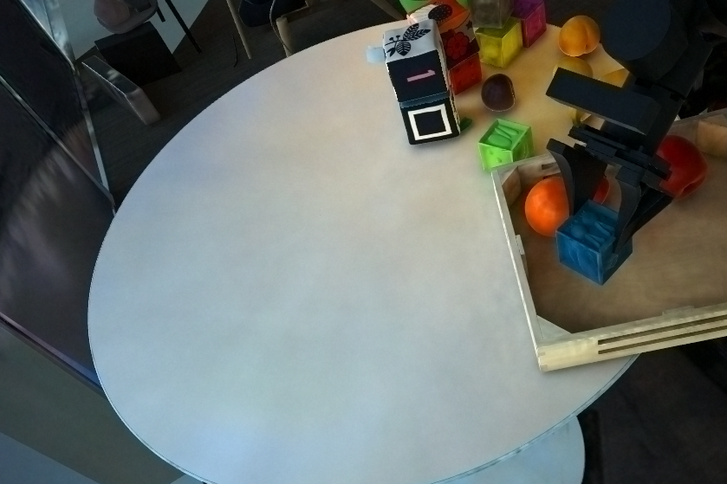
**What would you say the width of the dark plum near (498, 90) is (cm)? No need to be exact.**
Approximately 5 cm.

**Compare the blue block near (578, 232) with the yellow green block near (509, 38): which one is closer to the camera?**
The blue block.

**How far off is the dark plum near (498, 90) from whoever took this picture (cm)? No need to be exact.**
Approximately 93 cm.

